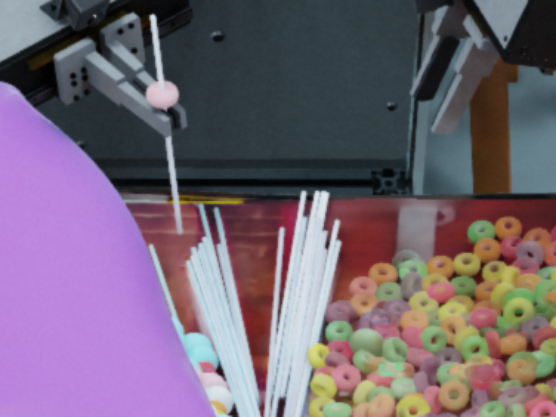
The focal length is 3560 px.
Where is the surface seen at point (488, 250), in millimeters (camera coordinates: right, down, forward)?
(131, 26, 2217)

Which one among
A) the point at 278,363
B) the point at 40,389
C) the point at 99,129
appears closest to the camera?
the point at 40,389

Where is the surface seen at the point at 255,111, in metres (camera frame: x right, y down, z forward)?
(-0.018, -0.075, 2.746)

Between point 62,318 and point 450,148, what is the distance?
1.58 metres

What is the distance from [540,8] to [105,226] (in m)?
0.37

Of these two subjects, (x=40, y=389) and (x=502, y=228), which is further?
(x=502, y=228)

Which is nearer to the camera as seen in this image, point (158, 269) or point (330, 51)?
point (158, 269)

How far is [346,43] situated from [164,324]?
3.585 ft

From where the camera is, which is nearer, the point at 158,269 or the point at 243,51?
the point at 158,269

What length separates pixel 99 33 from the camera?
7.216 feet

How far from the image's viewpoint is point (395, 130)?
2.72 meters

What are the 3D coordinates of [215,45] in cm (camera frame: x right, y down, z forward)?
(-5.0, -12.9, 280.7)

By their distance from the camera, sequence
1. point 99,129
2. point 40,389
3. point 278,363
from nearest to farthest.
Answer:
point 40,389
point 278,363
point 99,129

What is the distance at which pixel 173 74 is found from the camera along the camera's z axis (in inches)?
109.62

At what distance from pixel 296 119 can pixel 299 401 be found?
2.091ft

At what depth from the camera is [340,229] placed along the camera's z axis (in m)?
2.24

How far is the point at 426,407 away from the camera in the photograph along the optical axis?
82.82 inches

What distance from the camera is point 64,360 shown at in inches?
65.77

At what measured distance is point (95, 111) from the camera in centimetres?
275.9

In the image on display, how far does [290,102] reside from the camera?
2751 mm

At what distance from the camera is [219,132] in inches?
107.52

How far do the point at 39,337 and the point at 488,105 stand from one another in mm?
1393

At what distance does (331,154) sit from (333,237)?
0.48 metres
